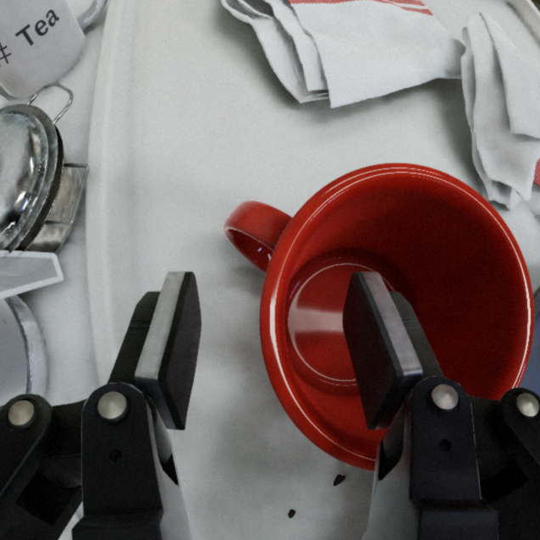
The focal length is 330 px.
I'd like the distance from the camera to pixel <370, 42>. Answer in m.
Approx. 0.179 metres

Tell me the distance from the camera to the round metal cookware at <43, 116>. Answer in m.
Approx. 0.136 metres

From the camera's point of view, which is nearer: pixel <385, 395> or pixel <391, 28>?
Pixel <385, 395>

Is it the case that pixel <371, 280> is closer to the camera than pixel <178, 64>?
Yes

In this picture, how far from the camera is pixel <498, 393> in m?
Approx. 0.083 metres

